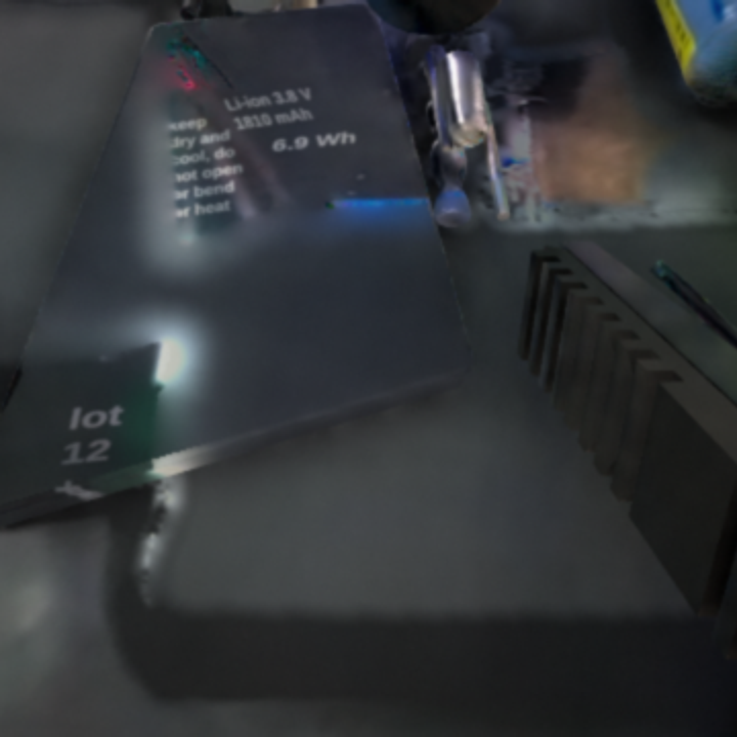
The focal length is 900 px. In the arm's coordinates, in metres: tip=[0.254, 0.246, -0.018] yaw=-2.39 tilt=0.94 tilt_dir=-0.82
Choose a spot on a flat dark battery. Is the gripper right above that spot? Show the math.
Flat dark battery: pixel (316, 203)
Where the gripper would land: (243, 342)
Gap right in the image ≈ 0.009 m
Gap up in the image ≈ 0.022 m
Image right, in the arm's axes = (cos(yaw), sin(yaw)) = (cos(-2.39), sin(-2.39)) = (-0.731, -0.683)
Image up, in the arm's axes = (-sin(yaw), cos(yaw)) = (0.683, -0.731)
Move = gap right · image right + gap up · image up = 0.009 · (-0.731, -0.683) + 0.022 · (0.683, -0.731) = (0.008, -0.022) m
Target = tip + move = (0.254, 0.246) + (0.008, -0.022) = (0.262, 0.224) m
Distance to move = √(0.008² + (-0.022)²) = 0.023 m
Lined up (within 0.02 m)? 0.023 ≥ 0.02, so no
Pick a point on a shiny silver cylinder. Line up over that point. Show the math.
Shiny silver cylinder: pixel (467, 115)
Where the gripper would land: (243, 342)
Gap right in the image ≈ 0.029 m
Gap up in the image ≈ 0.029 m
Image right, in the arm's axes = (cos(yaw), sin(yaw)) = (cos(-2.39), sin(-2.39)) = (-0.731, -0.683)
Image up, in the arm's axes = (-sin(yaw), cos(yaw)) = (0.683, -0.731)
Move = gap right · image right + gap up · image up = 0.029 · (-0.731, -0.683) + 0.029 · (0.683, -0.731) = (-0.001, -0.041) m
Target = tip + move = (0.254, 0.246) + (-0.001, -0.041) = (0.253, 0.205) m
Distance to move = √((-0.001)² + (-0.041)²) = 0.041 m
Already lined up (within 0.02 m)? 0.041 ≥ 0.02, so no
